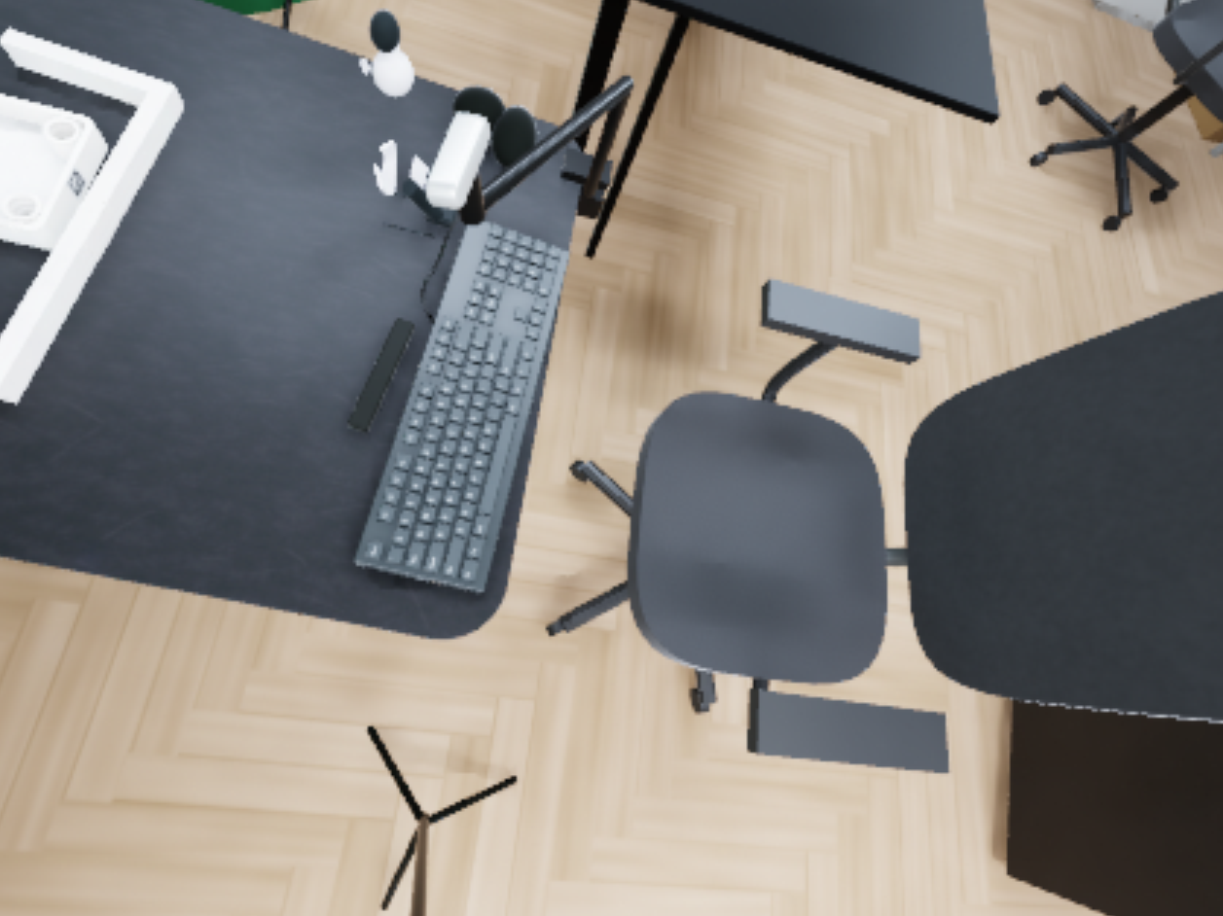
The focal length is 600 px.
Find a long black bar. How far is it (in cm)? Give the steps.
Location: (392, 360)
Edge pixels: (356, 430), (407, 321)
Apparent span = √((407 - 356)² + (430 - 321)²) = 120 px
Physical span ≈ 13.9 cm
Distance = focal length · physical span / apparent span = 600 · 13.9 / 120 = 69.5 cm
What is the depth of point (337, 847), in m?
1.138
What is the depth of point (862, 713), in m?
0.732
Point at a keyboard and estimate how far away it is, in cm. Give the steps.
Location: (474, 453)
Edge pixels: (411, 390), (527, 420)
Apparent span = √((527 - 411)² + (420 - 390)²) = 120 px
Physical span ≈ 13.0 cm
Distance = focal length · physical span / apparent span = 600 · 13.0 / 120 = 65.0 cm
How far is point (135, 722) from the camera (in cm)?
112.0
